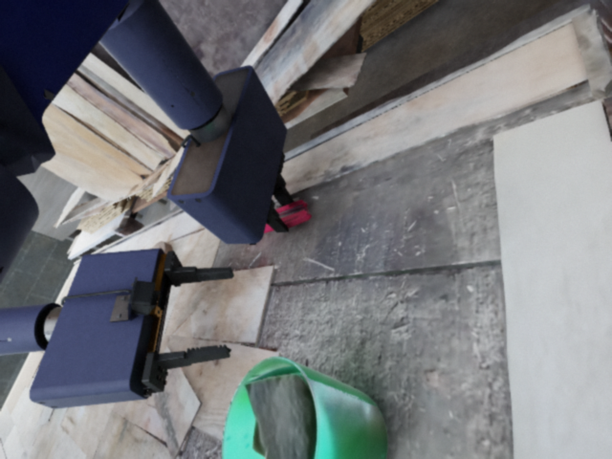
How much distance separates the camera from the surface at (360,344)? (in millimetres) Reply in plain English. 270 mm.
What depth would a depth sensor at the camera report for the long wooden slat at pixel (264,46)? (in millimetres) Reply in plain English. About 485 mm.
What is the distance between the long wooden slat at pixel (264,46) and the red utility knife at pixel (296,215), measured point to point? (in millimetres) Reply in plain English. About 273 mm.
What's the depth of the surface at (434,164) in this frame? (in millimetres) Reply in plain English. It's roughly 297 mm from the lens.
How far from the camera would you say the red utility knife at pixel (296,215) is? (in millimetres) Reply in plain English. Roughly 395 mm from the viewpoint.
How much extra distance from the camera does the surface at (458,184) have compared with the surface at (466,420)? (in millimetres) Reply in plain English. Just about 74 mm.
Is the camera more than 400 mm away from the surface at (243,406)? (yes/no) no
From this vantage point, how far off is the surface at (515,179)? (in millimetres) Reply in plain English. It's about 234 mm away.
